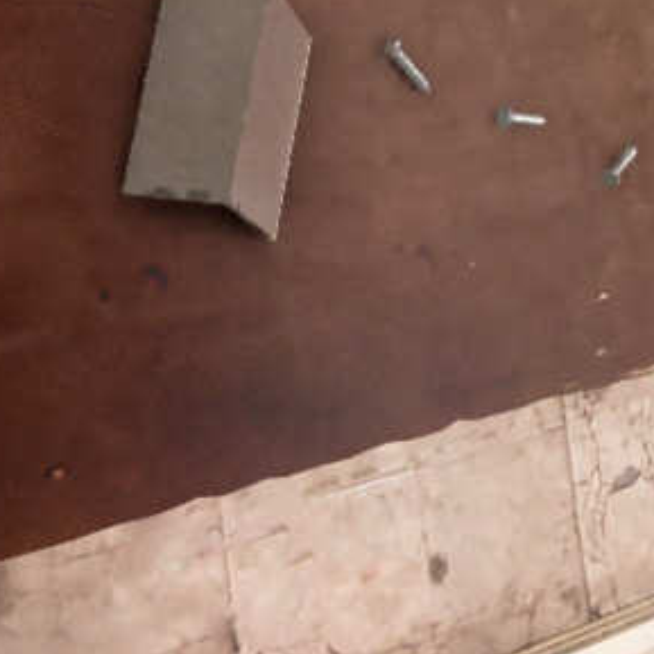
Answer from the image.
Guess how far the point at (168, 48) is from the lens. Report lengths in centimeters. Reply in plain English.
24.3 centimeters.
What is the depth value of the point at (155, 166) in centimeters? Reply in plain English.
Somewhere near 23.9 centimeters.
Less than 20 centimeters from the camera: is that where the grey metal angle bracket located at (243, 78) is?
No.
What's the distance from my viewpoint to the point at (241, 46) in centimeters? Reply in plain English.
Its depth is about 23.8 centimeters.
